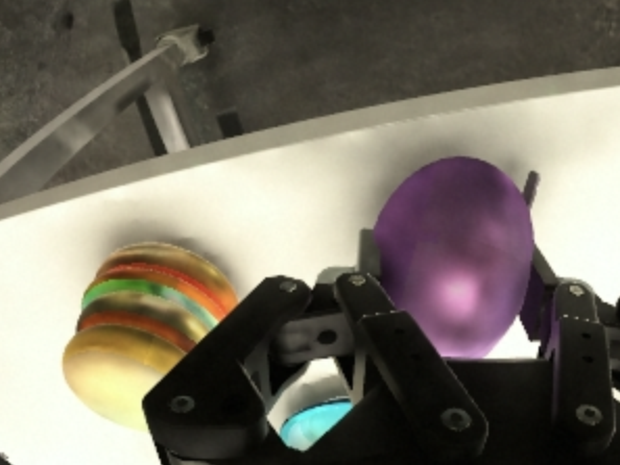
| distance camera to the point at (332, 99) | 0.96 meters. |
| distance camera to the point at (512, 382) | 0.09 meters. |
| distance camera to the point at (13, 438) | 0.37 meters. |
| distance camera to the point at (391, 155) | 0.17 meters. |
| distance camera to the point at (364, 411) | 0.08 meters. |
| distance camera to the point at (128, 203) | 0.19 meters. |
